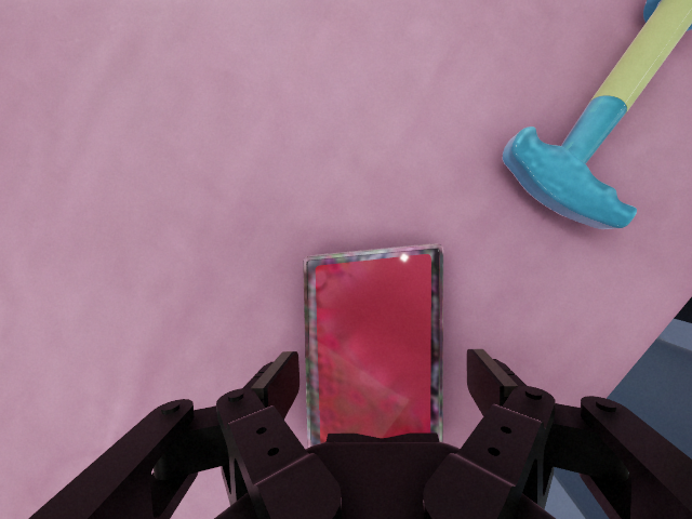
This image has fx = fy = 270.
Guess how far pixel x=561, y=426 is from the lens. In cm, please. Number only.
7.5

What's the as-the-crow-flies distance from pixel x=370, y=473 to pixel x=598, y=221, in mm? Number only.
157

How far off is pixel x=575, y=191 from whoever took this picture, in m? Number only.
0.126

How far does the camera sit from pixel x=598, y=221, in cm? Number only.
12.6

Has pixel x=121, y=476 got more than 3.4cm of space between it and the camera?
yes

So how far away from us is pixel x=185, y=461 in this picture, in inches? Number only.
3.5

